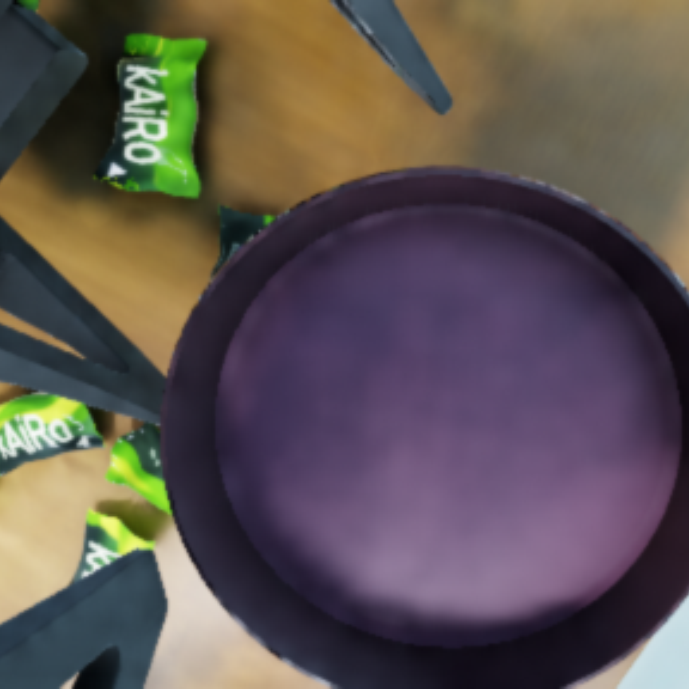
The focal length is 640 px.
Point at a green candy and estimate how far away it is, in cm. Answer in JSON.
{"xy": [144, 130], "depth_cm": 18.2}
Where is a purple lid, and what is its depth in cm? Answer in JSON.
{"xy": [470, 391], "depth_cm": 11.2}
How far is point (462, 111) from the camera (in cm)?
18.8
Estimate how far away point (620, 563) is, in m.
0.12
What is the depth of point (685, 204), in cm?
19.1
